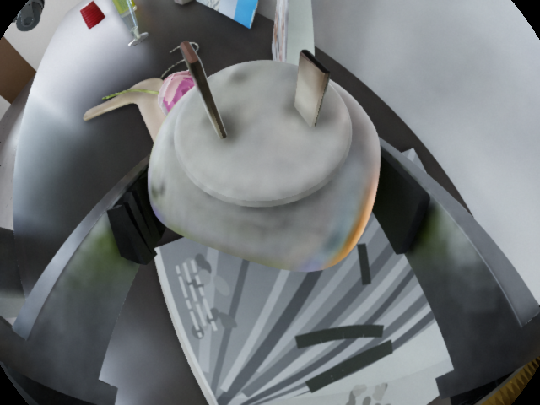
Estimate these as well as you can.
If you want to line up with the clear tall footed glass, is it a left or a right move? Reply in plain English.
Left.

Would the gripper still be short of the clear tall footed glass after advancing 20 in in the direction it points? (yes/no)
no

